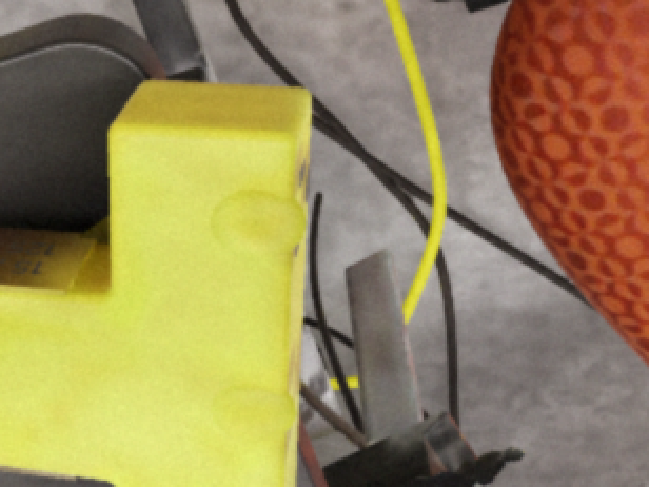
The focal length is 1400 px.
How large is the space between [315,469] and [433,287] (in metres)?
0.865

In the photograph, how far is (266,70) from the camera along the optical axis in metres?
1.076

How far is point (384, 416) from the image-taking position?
0.438 m

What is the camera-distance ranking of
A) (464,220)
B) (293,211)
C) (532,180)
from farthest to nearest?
(464,220) > (532,180) > (293,211)

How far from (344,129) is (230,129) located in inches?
34.16

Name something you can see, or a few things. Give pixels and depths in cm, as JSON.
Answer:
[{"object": "yellow power outlet splitter", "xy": [138, 300], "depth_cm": 24.4}]

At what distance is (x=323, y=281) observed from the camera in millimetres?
1171

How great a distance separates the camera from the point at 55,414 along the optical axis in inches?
10.13

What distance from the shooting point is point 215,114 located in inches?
9.31

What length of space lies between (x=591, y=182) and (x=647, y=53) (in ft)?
0.220

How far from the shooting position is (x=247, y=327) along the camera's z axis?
0.244 meters

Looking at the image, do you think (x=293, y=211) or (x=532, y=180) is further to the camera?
(x=532, y=180)

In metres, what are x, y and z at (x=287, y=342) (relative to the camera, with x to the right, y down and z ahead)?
(-0.007, 0.017, 0.246)

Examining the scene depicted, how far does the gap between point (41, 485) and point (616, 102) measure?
33.0 centimetres

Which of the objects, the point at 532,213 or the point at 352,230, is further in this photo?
the point at 352,230

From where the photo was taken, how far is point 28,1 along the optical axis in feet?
3.404

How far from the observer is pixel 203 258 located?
23.9 centimetres

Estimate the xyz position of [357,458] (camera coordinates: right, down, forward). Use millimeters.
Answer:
(9, 62, 407)
